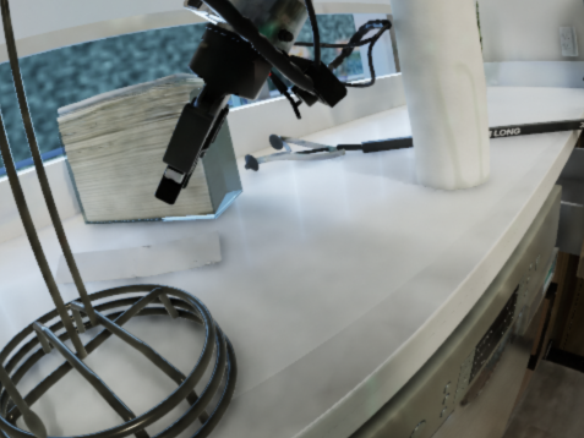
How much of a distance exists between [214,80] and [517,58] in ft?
5.081

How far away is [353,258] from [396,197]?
15.1 cm

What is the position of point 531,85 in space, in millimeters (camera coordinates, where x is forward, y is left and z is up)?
(1324, -1014, 526)

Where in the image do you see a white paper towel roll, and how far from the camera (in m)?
[452, 136], 0.419 m

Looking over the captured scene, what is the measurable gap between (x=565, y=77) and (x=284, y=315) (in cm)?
156.9

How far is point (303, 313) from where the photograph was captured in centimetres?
27.0

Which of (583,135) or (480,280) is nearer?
(480,280)

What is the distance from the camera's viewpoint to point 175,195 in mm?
356

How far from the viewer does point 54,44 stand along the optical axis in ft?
1.855

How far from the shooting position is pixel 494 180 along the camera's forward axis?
0.450 meters

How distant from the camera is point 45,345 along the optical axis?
0.777ft

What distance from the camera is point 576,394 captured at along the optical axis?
0.955m

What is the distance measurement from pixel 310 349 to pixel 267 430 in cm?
6.6

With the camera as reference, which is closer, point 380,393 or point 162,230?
point 380,393

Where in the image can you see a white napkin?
[130,258]

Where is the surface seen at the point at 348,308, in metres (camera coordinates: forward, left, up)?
(0.267, -0.041, -0.063)

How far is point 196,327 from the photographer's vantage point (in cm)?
27.0

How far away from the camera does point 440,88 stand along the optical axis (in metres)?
0.403

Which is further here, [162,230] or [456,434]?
[162,230]

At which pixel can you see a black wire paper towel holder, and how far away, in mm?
(5,426), 135 mm
